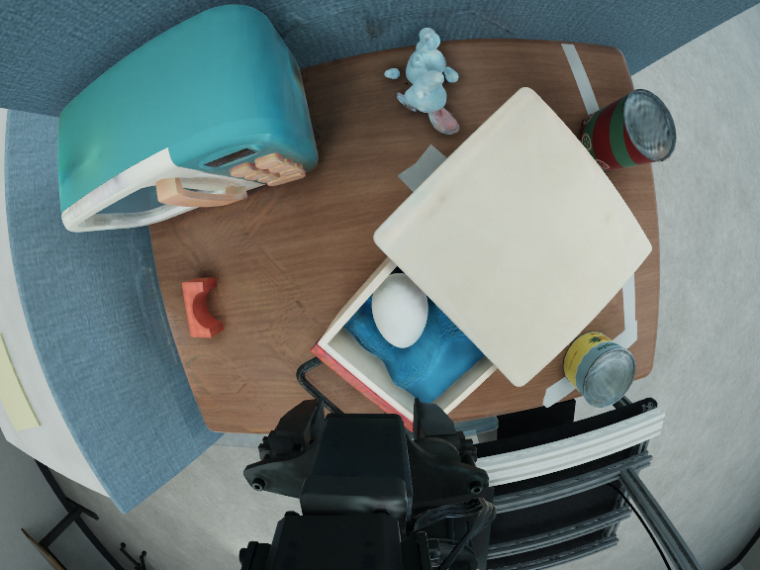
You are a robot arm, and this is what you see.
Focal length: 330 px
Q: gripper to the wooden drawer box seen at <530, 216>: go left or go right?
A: Right.
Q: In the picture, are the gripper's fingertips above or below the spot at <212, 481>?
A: Above.
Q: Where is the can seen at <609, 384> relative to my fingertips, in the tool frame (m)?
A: Right: 0.229 m, down: 0.034 m and forward: 0.072 m.
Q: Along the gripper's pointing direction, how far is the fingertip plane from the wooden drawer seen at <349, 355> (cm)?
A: Approx. 6.8 cm.
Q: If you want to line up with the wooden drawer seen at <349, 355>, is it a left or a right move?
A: Left.
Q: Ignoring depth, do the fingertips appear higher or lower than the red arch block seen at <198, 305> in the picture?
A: Lower.
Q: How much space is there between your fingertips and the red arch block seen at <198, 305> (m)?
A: Approx. 0.238 m.
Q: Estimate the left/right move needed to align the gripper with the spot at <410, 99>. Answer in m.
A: Right: 0.032 m.
